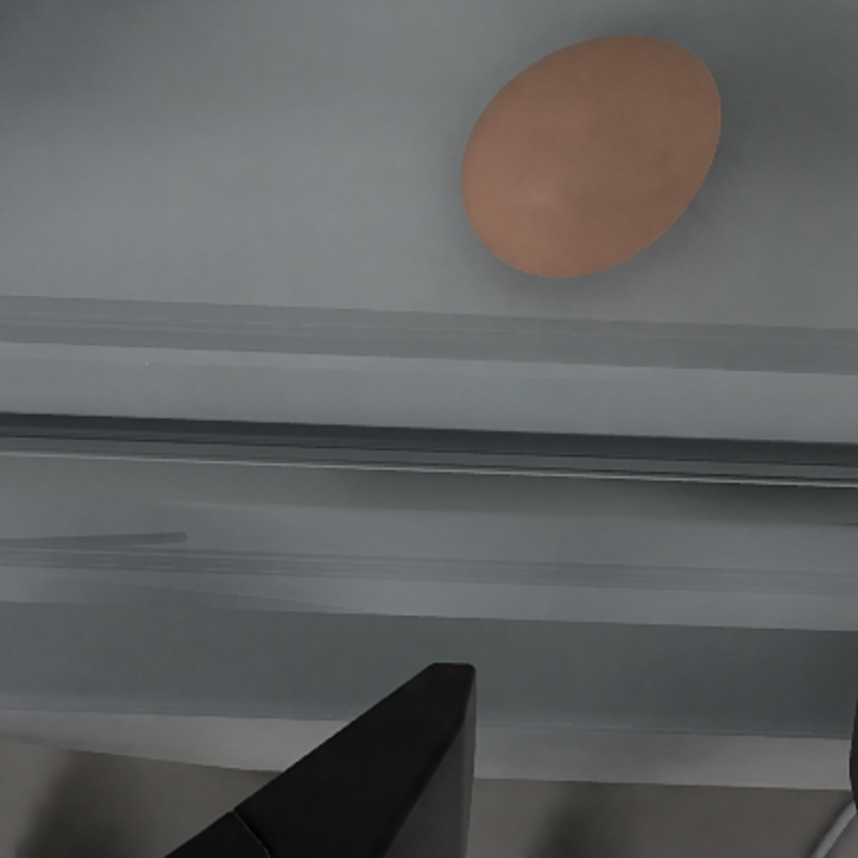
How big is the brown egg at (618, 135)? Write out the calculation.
Real size ~ 5.6 cm
Endpoints: (474, 232), (709, 75)
Size in pixels = sqrt((709 - 474)**2 + (232 - 75)**2) = 283 px
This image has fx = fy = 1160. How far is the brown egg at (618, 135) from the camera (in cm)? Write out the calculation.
Depth = focal length * real size / size in pixels = 1160 * 5.6 / 283 = 23.0 cm
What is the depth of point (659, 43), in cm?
22.8
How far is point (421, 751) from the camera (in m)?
0.082
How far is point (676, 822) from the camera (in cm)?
89.3
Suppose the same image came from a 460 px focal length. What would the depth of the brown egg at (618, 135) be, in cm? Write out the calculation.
Depth = focal length * real size / size in pixels = 460 * 5.6 / 283 = 9.1 cm
